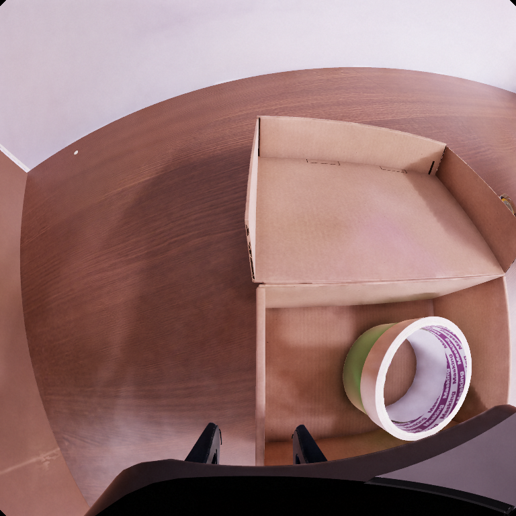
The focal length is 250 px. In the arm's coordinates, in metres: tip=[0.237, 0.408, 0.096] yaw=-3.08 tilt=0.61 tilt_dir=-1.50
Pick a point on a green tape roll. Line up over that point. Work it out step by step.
Green tape roll: at (412, 409)
Spot straight below the gripper: (256, 427)
Error right in the image ~ 0.134 m
Error up in the image ~ -0.029 m (measured parallel to the ground, though from here the point appears above the landing spot)
Image right, in the arm's axes = (cos(yaw), sin(yaw)) = (cos(-3.08), sin(-3.08)) = (-0.998, -0.062)
Image up, in the arm's axes = (-sin(yaw), cos(yaw)) = (0.062, -0.998)
Move = error right * image right + error up * image up = 0.134 * (-0.998, -0.062) + (-0.029) * (0.062, -0.998) = (-0.136, 0.021) m
New position = tip + move = (0.237, 0.408) + (-0.136, 0.021) = (0.101, 0.429) m
Distance to move = sqrt((-0.136)**2 + 0.021**2) = 0.138 m
Lined up before moving (within 0.02 m)? 0.138 >= 0.02, so no
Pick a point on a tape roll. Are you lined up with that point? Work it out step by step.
Tape roll: at (449, 397)
Spot straight below the gripper: (256, 427)
Error right in the image ~ 0.150 m
Error up in the image ~ -0.015 m (measured parallel to the ground, though from here the point appears above the landing spot)
Image right, in the arm's axes = (cos(yaw), sin(yaw)) = (cos(-3.08), sin(-3.08)) = (-0.998, -0.062)
Image up, in the arm's axes = (-sin(yaw), cos(yaw)) = (0.062, -0.998)
Move = error right * image right + error up * image up = 0.150 * (-0.998, -0.062) + (-0.015) * (0.062, -0.998) = (-0.151, 0.006) m
New position = tip + move = (0.237, 0.408) + (-0.151, 0.006) = (0.086, 0.414) m
Distance to move = sqrt((-0.151)**2 + 0.006**2) = 0.151 m
Lined up (within 0.02 m)? 0.151 >= 0.02, so no
